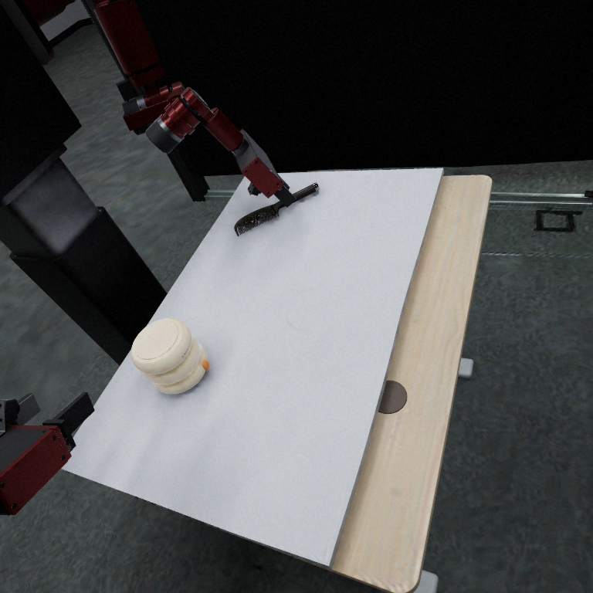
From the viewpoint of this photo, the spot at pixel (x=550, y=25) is 138.3 cm away.
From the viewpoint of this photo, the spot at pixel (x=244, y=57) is 181.2 cm away.
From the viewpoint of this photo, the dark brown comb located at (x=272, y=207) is 106.2 cm away.
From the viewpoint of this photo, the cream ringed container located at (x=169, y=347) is 73.6 cm away.
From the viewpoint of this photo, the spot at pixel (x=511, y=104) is 157.5 cm away.
